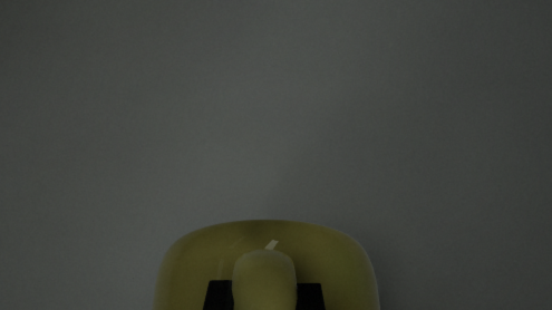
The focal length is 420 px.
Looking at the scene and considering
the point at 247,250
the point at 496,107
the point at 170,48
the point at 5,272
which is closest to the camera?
the point at 247,250

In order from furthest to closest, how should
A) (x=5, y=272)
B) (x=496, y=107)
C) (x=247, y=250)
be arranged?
(x=496, y=107) → (x=5, y=272) → (x=247, y=250)

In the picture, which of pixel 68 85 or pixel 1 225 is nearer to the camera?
pixel 1 225

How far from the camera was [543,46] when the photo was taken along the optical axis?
0.968 feet

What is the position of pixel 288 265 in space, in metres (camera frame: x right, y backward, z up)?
(0.003, -0.108, -0.028)

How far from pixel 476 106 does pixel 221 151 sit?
17.1 cm

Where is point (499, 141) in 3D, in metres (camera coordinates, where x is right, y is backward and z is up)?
(0.142, -0.272, 0.009)

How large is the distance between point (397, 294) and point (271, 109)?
0.14 m

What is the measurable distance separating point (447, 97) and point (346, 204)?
0.10m

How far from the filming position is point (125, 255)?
252mm

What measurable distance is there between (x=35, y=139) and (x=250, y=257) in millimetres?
233

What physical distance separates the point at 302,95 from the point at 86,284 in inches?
7.06

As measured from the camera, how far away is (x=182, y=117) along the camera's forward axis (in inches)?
11.15

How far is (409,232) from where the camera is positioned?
25.3 cm

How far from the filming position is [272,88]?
0.29 m

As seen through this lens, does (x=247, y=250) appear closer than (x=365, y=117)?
Yes

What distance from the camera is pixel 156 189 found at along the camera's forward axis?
0.27m

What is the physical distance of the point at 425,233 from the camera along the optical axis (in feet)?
0.83

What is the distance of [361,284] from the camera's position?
0.480ft

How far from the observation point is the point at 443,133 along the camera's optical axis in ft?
0.90

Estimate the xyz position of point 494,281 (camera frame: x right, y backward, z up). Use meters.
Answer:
(0.123, -0.243, -0.071)

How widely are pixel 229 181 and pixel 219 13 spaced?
13.2 centimetres

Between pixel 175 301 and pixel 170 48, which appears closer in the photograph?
pixel 175 301
